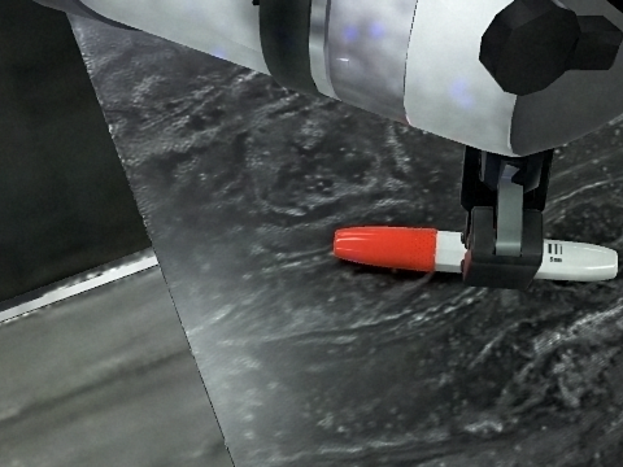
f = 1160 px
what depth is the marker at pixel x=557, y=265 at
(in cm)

56.6 cm

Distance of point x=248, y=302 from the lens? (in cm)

58.0 cm

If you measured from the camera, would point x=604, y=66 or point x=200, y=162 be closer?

point x=604, y=66

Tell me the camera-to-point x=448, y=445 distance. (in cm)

53.6 cm

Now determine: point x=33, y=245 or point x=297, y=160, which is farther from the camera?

point x=33, y=245

